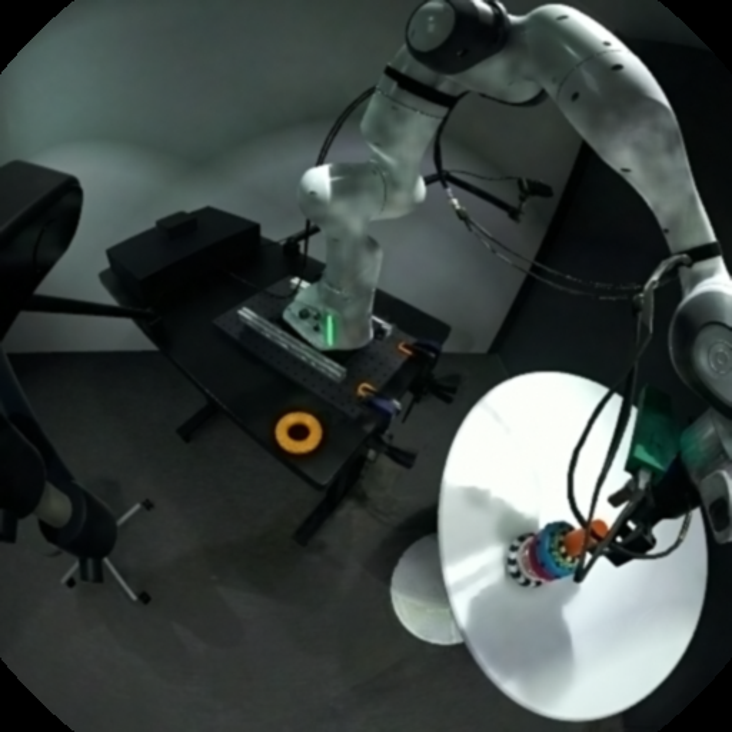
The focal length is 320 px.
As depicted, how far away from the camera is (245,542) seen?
1310 millimetres

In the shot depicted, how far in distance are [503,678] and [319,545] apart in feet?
3.954

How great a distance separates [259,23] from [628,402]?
5.631ft

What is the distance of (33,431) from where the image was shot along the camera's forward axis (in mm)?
94

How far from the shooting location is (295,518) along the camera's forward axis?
144.6 cm

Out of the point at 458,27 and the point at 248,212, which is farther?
the point at 248,212

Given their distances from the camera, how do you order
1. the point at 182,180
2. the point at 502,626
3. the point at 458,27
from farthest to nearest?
the point at 182,180 > the point at 502,626 > the point at 458,27

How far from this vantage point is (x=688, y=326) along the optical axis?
0.538ft

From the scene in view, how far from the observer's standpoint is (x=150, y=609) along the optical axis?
95.1 centimetres

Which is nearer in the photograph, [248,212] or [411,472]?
[248,212]

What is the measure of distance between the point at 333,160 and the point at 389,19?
30.74 inches

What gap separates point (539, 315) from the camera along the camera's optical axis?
200.8 centimetres

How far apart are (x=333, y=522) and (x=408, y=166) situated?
59.55 inches

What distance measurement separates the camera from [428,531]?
1492 mm

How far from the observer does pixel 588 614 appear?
378 mm

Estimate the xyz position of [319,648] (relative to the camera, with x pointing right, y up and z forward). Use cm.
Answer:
(-20.3, -123.3, 101.9)

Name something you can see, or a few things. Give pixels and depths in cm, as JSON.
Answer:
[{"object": "blue ring", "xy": [542, 549], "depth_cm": 38.0}, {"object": "yellow ring", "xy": [280, 436], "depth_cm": 57.2}, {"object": "ring stacking rack", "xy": [513, 572], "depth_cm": 42.7}]

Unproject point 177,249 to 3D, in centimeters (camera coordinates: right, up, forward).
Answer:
(-59.5, 36.9, 85.7)
